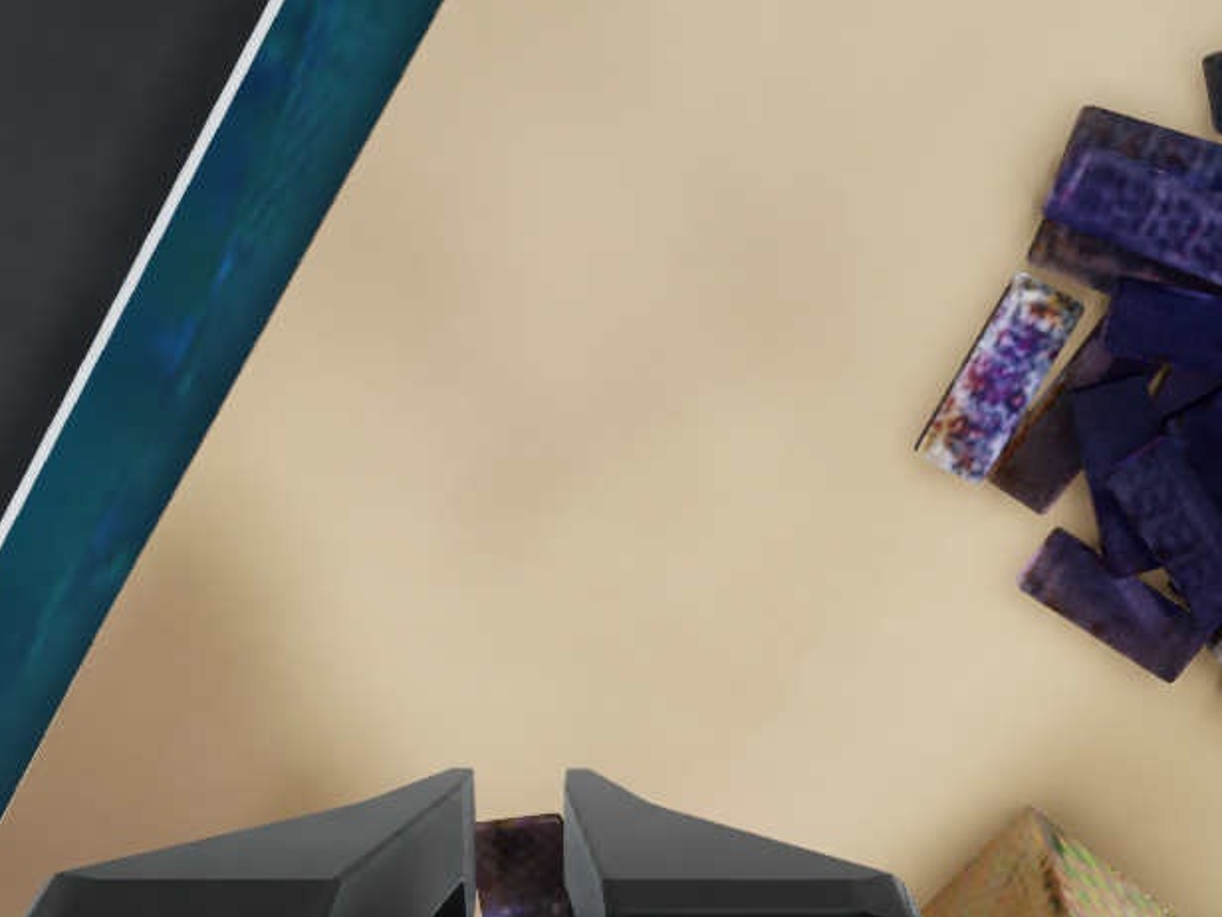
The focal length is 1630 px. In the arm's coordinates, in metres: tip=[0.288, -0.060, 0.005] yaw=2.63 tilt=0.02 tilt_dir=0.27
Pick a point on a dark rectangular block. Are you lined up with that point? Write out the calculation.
Dark rectangular block: pixel (1159, 648)
Going straight down, the gripper lands at: (544, 614)
Gap right in the image ≈ 0.087 m
Gap up in the image ≈ -0.003 m
Image right, in the arm's axes = (cos(yaw), sin(yaw)) = (cos(2.63), sin(2.63)) = (-0.872, 0.490)
Image up, in the arm's axes = (-sin(yaw), cos(yaw)) = (-0.490, -0.872)
Move = gap right × image right + gap up × image up = 0.087 × (-0.872, 0.490) + (-0.003) × (-0.490, -0.872) = (-0.074, 0.045) m
Goal = tip + move = (0.288, -0.060) + (-0.074, 0.045) = (0.214, -0.015) m
Length of the move = √((-0.074)² + 0.045²) = 0.087 m
Lined up (within 0.02 m)? 0.087 ≥ 0.02, so no
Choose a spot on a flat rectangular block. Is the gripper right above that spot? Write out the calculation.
Flat rectangular block: pixel (977, 392)
Going straight down, the gripper lands at: (544, 614)
Gap right in the image ≈ 0.058 m
Gap up in the image ≈ 0.034 m
Image right, in the arm's axes = (cos(yaw), sin(yaw)) = (cos(2.63), sin(2.63)) = (-0.872, 0.490)
Image up, in the arm's axes = (-sin(yaw), cos(yaw)) = (-0.490, -0.872)
Move = gap right × image right + gap up × image up = 0.058 × (-0.872, 0.490) + 0.034 × (-0.490, -0.872) = (-0.067, -0.001) m
Goal = tip + move = (0.288, -0.060) + (-0.067, -0.001) = (0.221, -0.061) m
Length of the move = √((-0.067)² + (-0.001)²) = 0.067 m
Lined up (within 0.02 m)? 0.067 ≥ 0.02, so no
